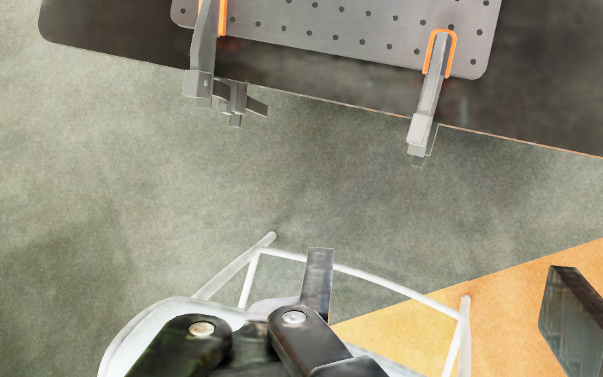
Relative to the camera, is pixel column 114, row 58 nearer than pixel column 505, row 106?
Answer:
Nope.
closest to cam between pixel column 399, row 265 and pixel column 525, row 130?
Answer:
Pixel column 525, row 130.
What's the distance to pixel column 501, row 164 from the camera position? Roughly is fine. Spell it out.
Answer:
Four feet.
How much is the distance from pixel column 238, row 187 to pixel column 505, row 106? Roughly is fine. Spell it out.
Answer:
Three feet.
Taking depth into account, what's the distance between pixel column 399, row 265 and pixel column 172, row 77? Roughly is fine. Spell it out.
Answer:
Two feet.
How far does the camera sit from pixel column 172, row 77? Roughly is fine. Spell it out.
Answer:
Four feet.
